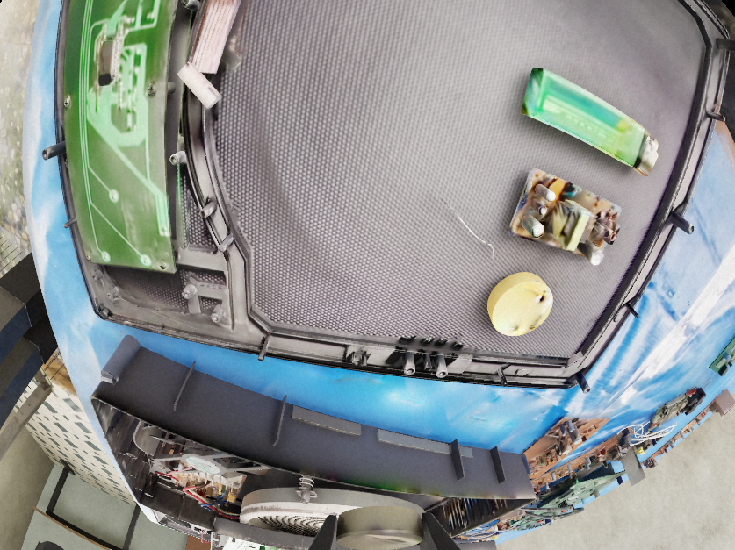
Quick sanity check: is the small brown circuit board located at (552, 213) closer than 0.37 m to the end effector tips?
[A] Yes [B] No
A
How far does the camera sit from the brown circuit board located at (563, 442)?
[A] 0.407 m [B] 0.281 m
B
Are you pointing at the yellow disc located at (510, 317) closely enough that the miss is under 0.045 m?
[A] No [B] Yes
A
For alignment with the green lighter located at (548, 99), how should the TCP move sideways and vertically in the tool frame?
[A] 0.071 m to the right / 0.162 m down [B] 0.071 m to the left / 0.162 m up [C] 0.071 m to the right / 0.162 m up [D] 0.071 m to the left / 0.162 m down
C
How far does the hand have to reach forward to get level with the green lighter located at (548, 99)?
[A] 0.020 m [B] 0.040 m [C] 0.164 m [D] 0.081 m
B
Which direction and how far sideways to align the fingertips with the brown circuit board located at (563, 442)?
[A] 0.214 m to the right [B] 0.214 m to the left
A
